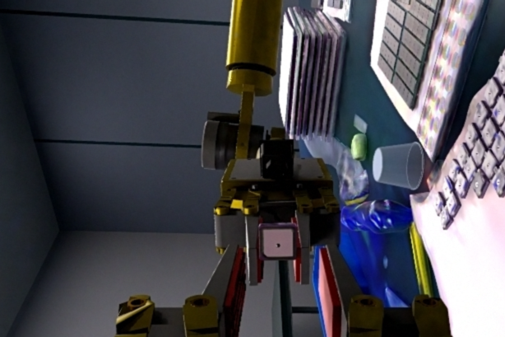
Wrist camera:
- Which vertical adjustment, up or down in the camera picture, aims the jaws straight at the point at x=460, y=274?
Options: down | up
- down
- Please tell me the depth of the square component at x=284, y=242 as seen from the camera.
Options: 14.5 centimeters | 26.2 centimeters
- 26.2 centimeters
- From the jaws, how far left or right is the point at x=302, y=180?
- 1.7 centimeters to the right.
- how far forward must the claw go to be level with the point at x=460, y=274
Options: 17.8 centimeters | 25.6 centimeters
- 25.6 centimeters
- How far away along the pointing direction is the point at x=302, y=180 from the gripper fingertips?
Options: 8.5 centimeters | 12.2 centimeters | 17.5 centimeters | 6.0 centimeters
- 17.5 centimeters
- Looking down from my wrist, is the point at x=460, y=274 off to my left?
Options: Yes | No
- No
